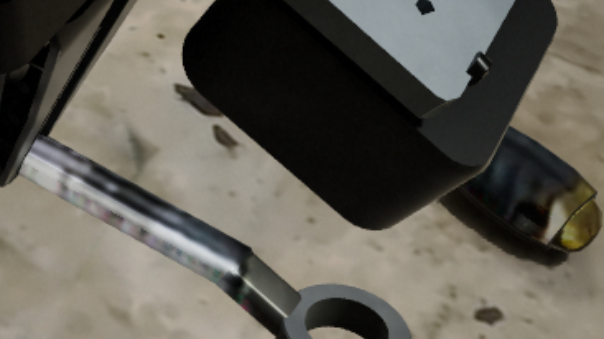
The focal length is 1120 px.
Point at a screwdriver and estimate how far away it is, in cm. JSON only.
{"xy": [509, 183], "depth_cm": 44.0}
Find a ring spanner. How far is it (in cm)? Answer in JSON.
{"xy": [214, 246], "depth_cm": 23.9}
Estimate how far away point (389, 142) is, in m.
0.148
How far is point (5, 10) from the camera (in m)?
0.153
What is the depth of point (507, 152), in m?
0.442
